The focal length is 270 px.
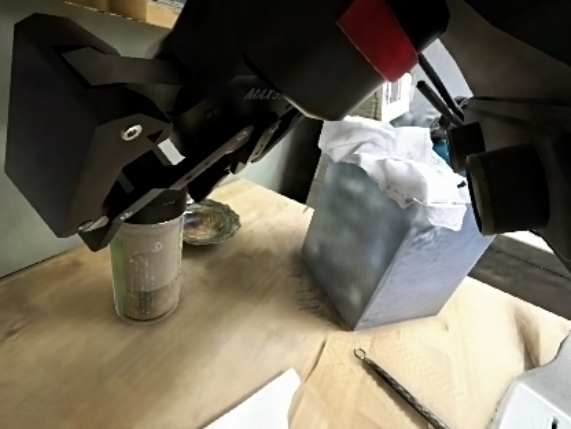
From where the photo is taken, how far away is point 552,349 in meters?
0.290

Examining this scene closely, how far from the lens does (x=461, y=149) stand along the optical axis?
0.110m

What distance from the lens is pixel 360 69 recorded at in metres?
0.076

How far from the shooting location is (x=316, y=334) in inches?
9.06

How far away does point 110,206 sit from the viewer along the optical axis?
0.341 feet

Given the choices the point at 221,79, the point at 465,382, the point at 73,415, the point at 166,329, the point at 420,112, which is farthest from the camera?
the point at 420,112

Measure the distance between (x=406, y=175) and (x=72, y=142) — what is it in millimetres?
188

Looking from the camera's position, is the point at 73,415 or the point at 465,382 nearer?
the point at 73,415

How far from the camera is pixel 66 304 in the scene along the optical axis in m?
0.194

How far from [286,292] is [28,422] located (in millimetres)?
191

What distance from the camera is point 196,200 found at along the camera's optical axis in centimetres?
19.3

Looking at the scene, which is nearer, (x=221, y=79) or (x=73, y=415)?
(x=221, y=79)

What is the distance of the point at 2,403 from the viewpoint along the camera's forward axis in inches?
5.40

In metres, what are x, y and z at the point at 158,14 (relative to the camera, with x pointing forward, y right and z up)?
(0.172, -0.083, 0.129)

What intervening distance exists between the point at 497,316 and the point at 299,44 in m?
0.371

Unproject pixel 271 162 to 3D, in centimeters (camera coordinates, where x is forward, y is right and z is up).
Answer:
(59.4, -3.5, 11.3)

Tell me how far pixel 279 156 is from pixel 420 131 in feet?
1.326
